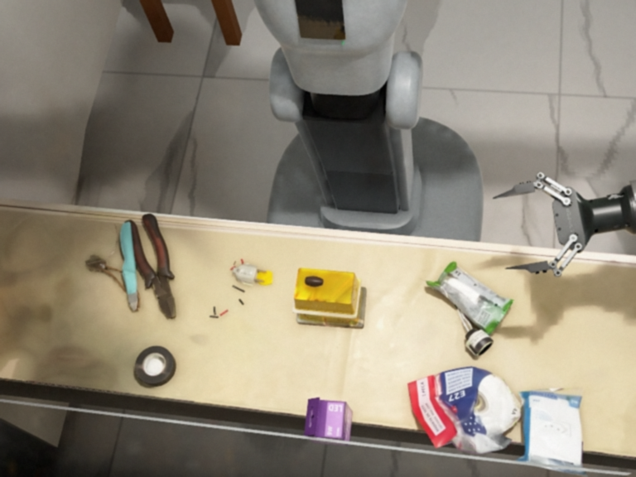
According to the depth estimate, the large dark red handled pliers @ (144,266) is 1.5 meters from the camera.
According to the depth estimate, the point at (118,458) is 2.3 meters from the camera.
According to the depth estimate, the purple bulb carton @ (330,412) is 1.3 meters from the camera.
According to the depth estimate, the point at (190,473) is 2.2 meters from the camera.
